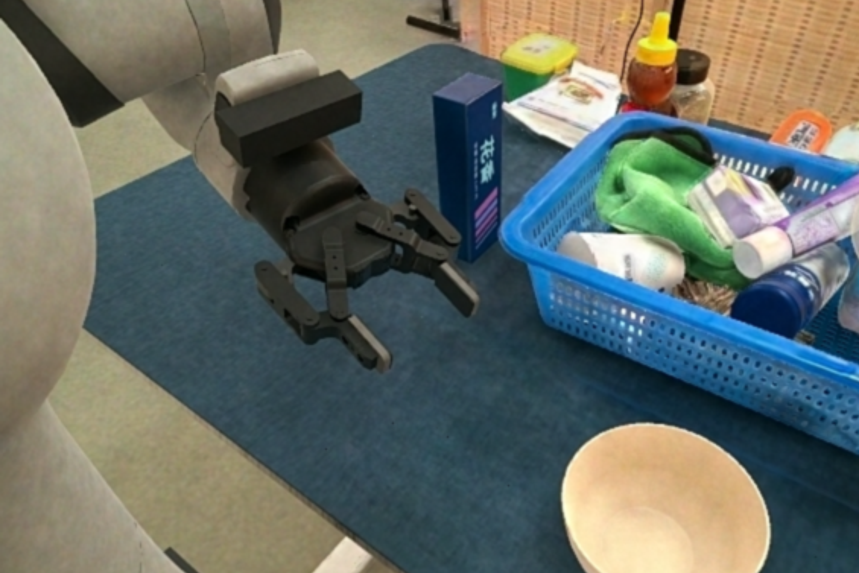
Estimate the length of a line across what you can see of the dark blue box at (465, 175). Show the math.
Actual size ≈ 17.0 cm
Opposite edges: (465, 261), (467, 73)
Size in pixels = sqrt((467 - 465)^2 + (261 - 73)^2) = 188 px
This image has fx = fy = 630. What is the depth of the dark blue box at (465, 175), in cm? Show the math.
Distance from the camera = focal length * actual size / size in pixels = 630 * 17.0 / 188 = 57.0 cm
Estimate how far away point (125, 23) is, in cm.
36.0
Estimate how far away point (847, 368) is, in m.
0.380
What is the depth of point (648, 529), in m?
0.413
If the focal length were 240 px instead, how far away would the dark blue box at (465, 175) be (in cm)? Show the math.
Distance from the camera = focal length * actual size / size in pixels = 240 * 17.0 / 188 = 21.7 cm
